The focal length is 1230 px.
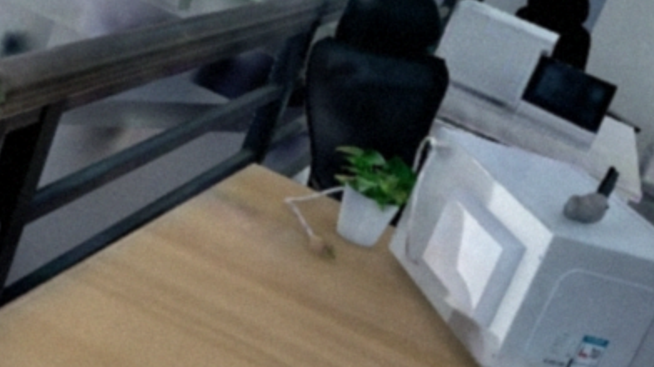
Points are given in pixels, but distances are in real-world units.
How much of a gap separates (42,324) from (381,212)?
0.873 m

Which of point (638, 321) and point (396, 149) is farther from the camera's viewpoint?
point (396, 149)

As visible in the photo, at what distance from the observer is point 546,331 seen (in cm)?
188.2

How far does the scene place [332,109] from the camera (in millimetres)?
3119

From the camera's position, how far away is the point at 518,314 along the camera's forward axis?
6.099 ft

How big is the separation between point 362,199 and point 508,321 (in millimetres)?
469

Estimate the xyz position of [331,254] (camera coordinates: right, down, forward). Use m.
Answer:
(0.007, 0.124, 2.154)

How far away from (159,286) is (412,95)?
1644mm

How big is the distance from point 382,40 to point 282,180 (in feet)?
2.627

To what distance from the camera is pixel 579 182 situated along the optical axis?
221.1 centimetres

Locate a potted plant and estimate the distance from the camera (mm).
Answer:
[364,216], 2266 mm

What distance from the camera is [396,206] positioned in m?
2.269

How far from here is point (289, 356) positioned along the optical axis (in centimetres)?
172.8

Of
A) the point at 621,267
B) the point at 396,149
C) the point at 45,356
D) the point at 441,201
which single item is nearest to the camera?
the point at 45,356

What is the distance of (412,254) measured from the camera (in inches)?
86.47

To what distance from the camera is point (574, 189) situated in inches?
84.46

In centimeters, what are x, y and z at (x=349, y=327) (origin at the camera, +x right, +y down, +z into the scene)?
(3.5, 22.4, 190.9)
